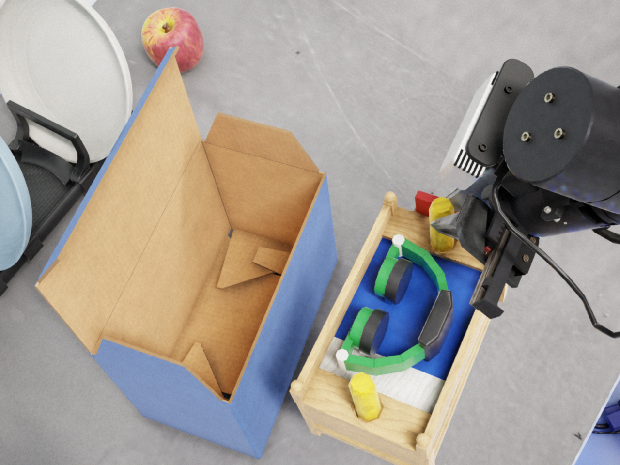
Operator: How far away does the headphones near column 440, row 324 sit from the point where this was shot (millimetres)?
Robot: 589 mm
Operator: Please tell me the depth of the spot at pixel column 288, row 75 as seen from the camera. In millimetres, please.
Robot: 993 mm
Operator: As seen in the photo, which lies farther from the camera: the spot at pixel column 284, row 103 or the box near column 173, row 199?
Robot: the spot at pixel column 284, row 103
Operator: How much distance separates the camera from the spot at pixel column 158, row 462 (millimetres)?
Robot: 773 mm
